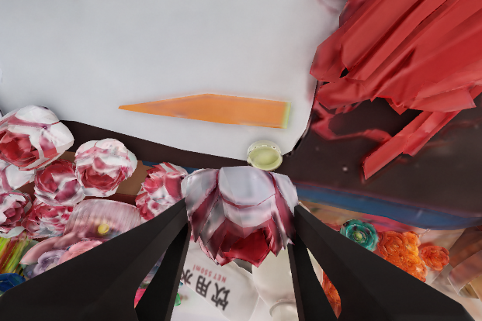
To point my fingers straight at the red paper strips near (419, 67), up or down in my image? Tell me briefly. I'd say up.
Relative to the gripper's current aim, how far over and up or down is the orange paper strip near (209, 104)? Tell me briefly. Approximately 28 millimetres left and 33 millimetres up.
With respect to the gripper, is the small yellow cap located on the left or on the right? Tell me briefly. Right, as far as I can tell.
Does the red paper strips near (419, 67) sit on the left-hand side of the gripper in this picture? no
